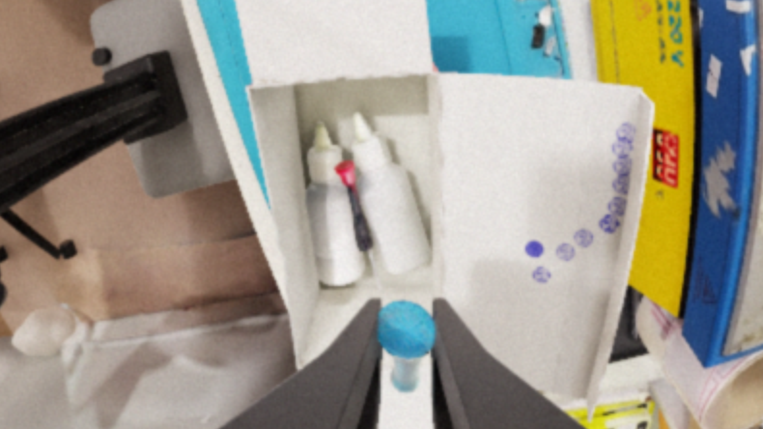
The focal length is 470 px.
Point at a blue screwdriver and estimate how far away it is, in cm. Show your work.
Location: (396, 323)
Edges: (382, 346), (432, 346)
Size in the image = 432 - 382 = 50 px
Real size ≈ 1.1 cm
Distance = focal length · real size / size in the image = 470 · 1.1 / 50 = 10.3 cm
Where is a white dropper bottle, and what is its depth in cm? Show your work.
Location: (410, 252)
Edges: (378, 172), (411, 271)
Size in the image = √((411 - 378)² + (271 - 172)²) = 104 px
Real size ≈ 7.1 cm
Distance = focal length · real size / size in the image = 470 · 7.1 / 104 = 32.1 cm
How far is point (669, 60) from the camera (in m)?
0.222
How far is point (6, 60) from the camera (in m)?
0.975
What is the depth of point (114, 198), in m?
1.180
